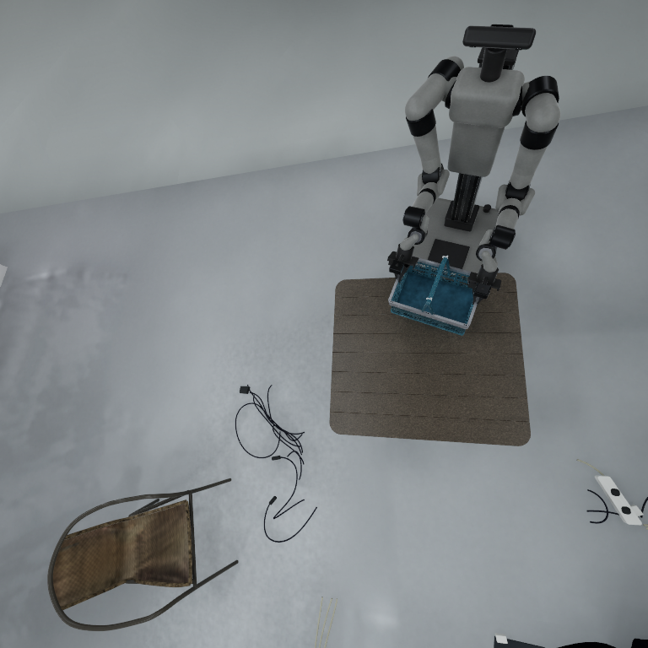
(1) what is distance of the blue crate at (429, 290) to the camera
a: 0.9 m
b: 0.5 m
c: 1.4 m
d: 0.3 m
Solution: c
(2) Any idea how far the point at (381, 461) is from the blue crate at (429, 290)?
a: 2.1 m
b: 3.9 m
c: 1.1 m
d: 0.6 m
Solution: c
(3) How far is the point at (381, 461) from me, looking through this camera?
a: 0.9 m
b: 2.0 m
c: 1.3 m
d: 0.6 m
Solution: b
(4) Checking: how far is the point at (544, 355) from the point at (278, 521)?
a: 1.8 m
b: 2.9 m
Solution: a
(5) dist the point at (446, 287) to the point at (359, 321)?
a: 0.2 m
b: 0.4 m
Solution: b
